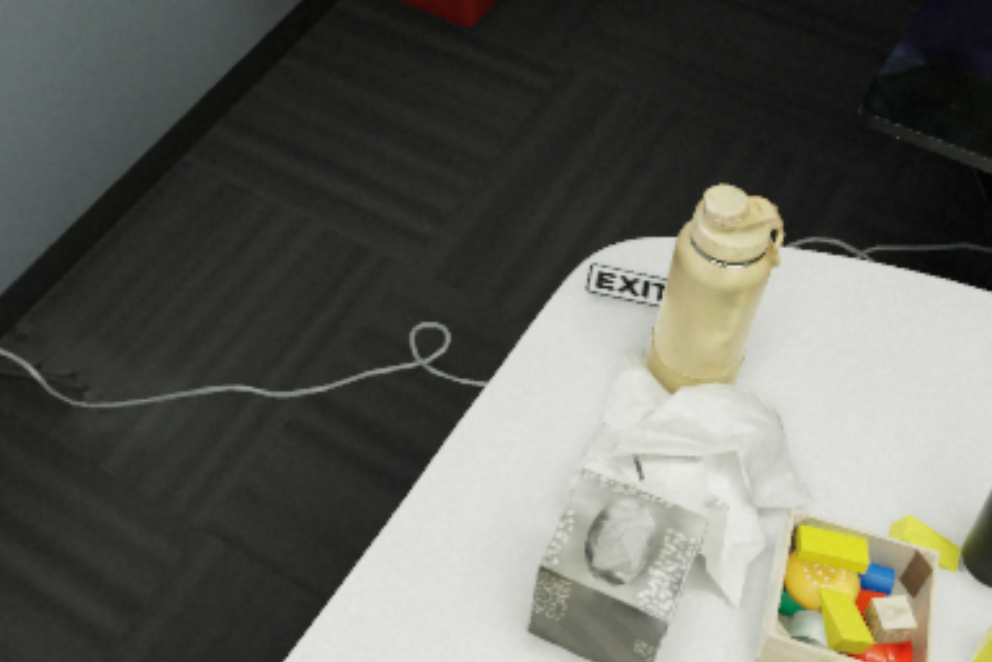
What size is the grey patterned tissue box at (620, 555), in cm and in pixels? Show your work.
Physical size ≈ 16.2 cm
Edges: (580, 656), (646, 492)
Size in pixels = √((646 − 580)² + (656 − 492)²) = 177 px
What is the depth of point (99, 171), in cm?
241.6
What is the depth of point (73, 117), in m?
2.28
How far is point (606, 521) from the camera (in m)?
1.18
